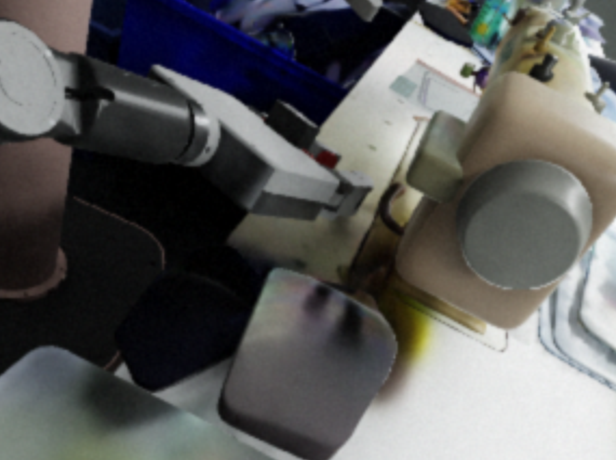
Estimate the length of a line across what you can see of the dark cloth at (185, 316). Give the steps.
Physical size: about 8.5 cm
Edge pixels: (151, 282), (226, 358)
Size in pixels = sqrt((226 - 151)^2 + (358 - 282)^2) = 107 px
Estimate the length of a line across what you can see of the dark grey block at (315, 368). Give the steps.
Physical size: about 10.6 cm
Edge pixels: (240, 337), (375, 393)
Size in pixels = sqrt((375 - 240)^2 + (393 - 337)^2) = 146 px
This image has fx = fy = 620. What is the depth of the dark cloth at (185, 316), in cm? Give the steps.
Depth = focal length * physical size / size in pixels = 620 * 8.5 / 107 = 49.3 cm
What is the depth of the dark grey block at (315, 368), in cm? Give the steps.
Depth = focal length * physical size / size in pixels = 620 * 10.6 / 146 = 45.0 cm
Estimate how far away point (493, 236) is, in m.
0.438
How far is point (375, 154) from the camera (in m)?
0.830
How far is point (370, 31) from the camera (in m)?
1.545
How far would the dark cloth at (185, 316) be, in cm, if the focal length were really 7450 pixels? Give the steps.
Depth = focal length * physical size / size in pixels = 7450 * 8.5 / 107 = 591.8 cm
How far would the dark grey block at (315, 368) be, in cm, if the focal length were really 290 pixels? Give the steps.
Depth = focal length * physical size / size in pixels = 290 * 10.6 / 146 = 21.1 cm
